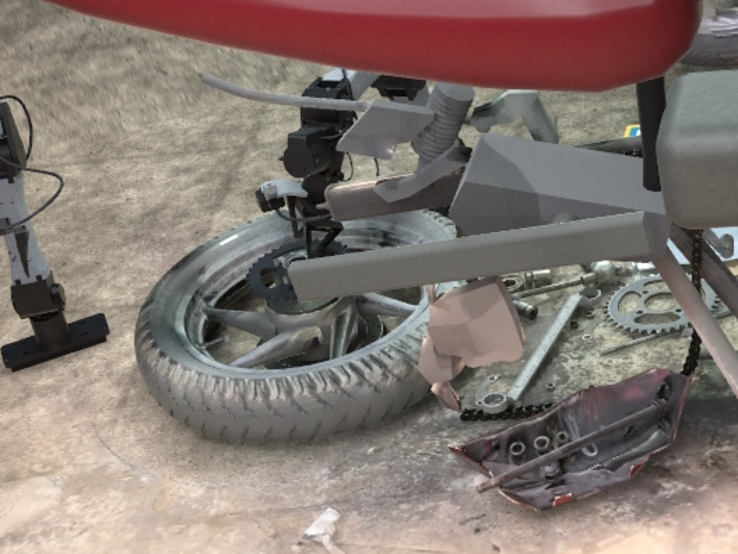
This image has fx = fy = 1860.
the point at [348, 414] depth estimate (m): 2.97
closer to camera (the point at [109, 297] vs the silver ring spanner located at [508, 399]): silver ring spanner located at [508, 399]
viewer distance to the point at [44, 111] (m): 4.35
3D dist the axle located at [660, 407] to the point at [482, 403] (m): 0.29
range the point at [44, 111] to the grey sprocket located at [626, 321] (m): 1.78
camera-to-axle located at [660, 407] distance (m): 2.81
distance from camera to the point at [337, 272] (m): 2.67
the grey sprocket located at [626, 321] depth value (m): 3.10
